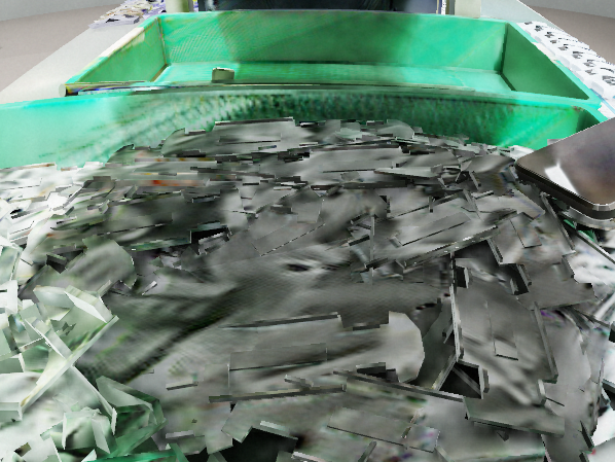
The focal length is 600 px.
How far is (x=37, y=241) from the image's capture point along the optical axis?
1.017ft

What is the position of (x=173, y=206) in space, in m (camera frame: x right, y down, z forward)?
(-0.075, -0.015, 0.336)

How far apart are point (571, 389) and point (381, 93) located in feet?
0.837

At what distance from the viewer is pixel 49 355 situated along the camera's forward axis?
0.239m

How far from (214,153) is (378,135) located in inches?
4.35

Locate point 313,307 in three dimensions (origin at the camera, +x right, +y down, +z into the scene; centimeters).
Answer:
(0.3, 3.5, 28.2)

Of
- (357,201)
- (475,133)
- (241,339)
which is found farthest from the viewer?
(475,133)

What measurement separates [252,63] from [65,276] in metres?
0.642

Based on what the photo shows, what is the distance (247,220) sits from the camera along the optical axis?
1.072ft

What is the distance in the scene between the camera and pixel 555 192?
0.324 m

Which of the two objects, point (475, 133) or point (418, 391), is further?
point (475, 133)

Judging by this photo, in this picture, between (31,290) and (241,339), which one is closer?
(241,339)

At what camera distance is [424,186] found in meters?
0.354

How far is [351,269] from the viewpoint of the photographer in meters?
0.307

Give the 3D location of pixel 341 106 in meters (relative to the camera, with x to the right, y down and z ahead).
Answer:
(0.026, -0.091, 0.436)

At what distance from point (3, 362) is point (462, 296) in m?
0.205

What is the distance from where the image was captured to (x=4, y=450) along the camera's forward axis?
0.207 meters

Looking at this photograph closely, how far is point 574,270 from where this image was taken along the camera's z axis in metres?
0.297

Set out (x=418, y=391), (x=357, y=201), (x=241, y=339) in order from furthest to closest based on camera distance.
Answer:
(x=357, y=201), (x=241, y=339), (x=418, y=391)

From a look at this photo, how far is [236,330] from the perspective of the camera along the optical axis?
26.9cm

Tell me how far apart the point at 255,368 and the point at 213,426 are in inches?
1.26

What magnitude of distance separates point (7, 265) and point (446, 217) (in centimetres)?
23.3
